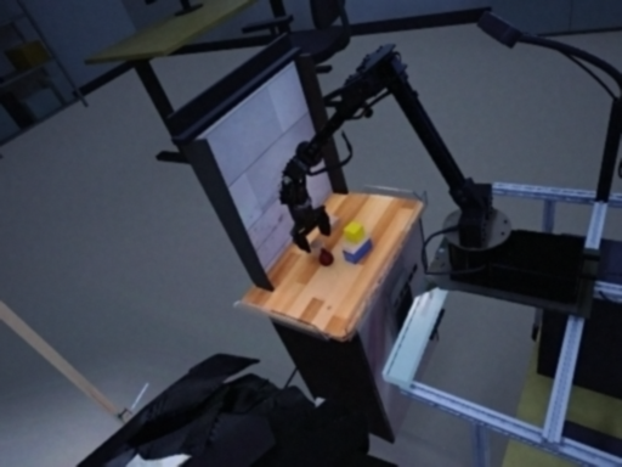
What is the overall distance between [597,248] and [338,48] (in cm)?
192.5

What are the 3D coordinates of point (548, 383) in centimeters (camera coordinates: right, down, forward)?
(53.2, 33.6, 95.6)

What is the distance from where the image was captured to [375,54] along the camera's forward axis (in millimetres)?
591

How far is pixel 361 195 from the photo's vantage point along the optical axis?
105.8 centimetres

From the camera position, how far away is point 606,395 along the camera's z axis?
90.5cm

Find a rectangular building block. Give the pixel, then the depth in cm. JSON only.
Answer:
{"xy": [348, 255], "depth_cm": 87.7}

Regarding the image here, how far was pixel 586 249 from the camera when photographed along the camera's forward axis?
0.714 m

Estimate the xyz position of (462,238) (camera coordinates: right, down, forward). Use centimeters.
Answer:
(22.9, 0.8, 64.7)

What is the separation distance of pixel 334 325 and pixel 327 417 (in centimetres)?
16.2

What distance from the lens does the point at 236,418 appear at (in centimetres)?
67.5

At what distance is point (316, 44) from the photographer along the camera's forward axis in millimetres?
2319

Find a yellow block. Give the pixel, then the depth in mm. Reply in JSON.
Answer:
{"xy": [354, 232], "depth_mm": 842}

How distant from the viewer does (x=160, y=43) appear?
2.234 meters

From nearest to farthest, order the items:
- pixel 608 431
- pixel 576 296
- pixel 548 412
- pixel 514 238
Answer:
pixel 548 412 < pixel 576 296 < pixel 514 238 < pixel 608 431

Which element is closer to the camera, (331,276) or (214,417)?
(214,417)

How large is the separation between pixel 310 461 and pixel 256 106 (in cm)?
62.6

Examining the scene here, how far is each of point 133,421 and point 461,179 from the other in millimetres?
674

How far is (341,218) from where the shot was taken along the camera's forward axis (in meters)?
1.010

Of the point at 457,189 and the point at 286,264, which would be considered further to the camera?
the point at 286,264
